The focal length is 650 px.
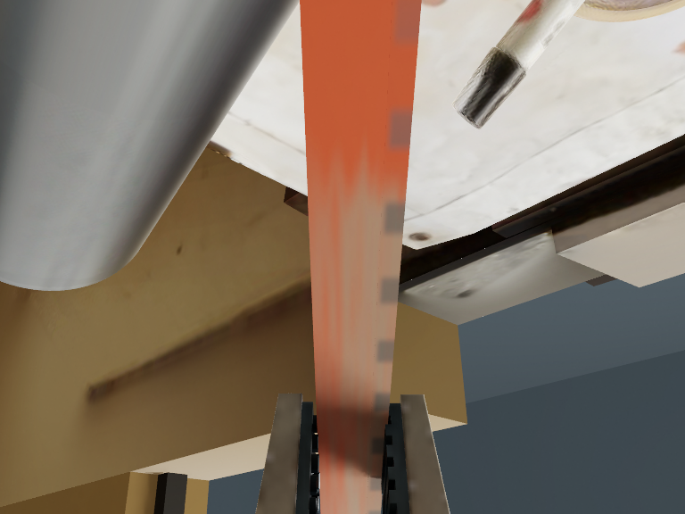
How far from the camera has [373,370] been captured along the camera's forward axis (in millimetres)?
105

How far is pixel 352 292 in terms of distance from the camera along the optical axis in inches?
3.66

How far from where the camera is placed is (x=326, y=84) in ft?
0.24

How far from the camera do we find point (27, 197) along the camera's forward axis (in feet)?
0.80

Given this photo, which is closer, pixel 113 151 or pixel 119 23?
pixel 119 23

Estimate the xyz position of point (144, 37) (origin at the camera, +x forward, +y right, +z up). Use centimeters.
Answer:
(17.5, -5.3, 5.9)

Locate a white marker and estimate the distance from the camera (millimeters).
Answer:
(479, 90), 229 millimeters

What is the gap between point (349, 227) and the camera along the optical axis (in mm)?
85

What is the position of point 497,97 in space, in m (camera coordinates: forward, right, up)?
(0.231, 0.055, 0.056)

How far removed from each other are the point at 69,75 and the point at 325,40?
0.14 m

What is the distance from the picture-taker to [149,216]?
28.7cm

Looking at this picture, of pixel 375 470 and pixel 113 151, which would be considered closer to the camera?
pixel 375 470

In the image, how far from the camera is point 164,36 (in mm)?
176

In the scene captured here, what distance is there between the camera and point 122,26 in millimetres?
171

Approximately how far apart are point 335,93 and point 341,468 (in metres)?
0.08

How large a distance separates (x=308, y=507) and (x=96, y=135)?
0.505ft

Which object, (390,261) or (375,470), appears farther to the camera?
(375,470)

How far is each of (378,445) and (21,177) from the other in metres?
0.18
